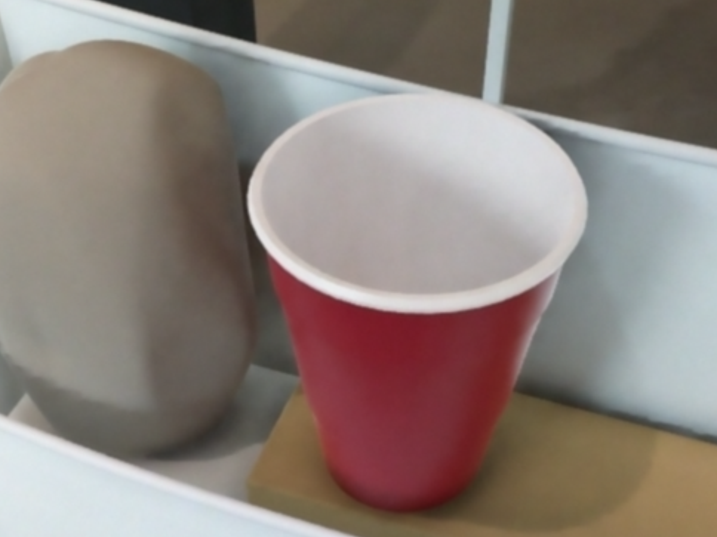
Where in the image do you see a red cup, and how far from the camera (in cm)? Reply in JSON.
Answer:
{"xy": [461, 191], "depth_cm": 34.0}

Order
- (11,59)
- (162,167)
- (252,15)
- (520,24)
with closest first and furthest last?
(162,167) → (11,59) → (252,15) → (520,24)

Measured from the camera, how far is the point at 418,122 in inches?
12.95

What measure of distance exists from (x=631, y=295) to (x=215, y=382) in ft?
0.48

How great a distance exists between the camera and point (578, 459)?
14.50 inches

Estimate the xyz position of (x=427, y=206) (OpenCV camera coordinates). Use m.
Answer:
(0.023, -0.021, 0.347)

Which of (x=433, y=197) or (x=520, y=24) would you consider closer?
(x=433, y=197)

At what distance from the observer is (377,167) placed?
338 mm

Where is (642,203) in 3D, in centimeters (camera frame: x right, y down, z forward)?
(8.9, -2.0, 32.6)

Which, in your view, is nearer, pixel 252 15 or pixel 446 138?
pixel 446 138

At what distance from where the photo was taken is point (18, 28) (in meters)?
0.38

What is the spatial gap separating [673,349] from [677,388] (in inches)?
0.75

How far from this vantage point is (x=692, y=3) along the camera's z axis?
5.485ft

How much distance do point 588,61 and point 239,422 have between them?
1.24 metres

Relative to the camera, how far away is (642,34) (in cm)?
159.5

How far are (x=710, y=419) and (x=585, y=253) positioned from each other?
84 millimetres

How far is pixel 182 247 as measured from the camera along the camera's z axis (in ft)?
1.08

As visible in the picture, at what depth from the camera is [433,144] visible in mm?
333
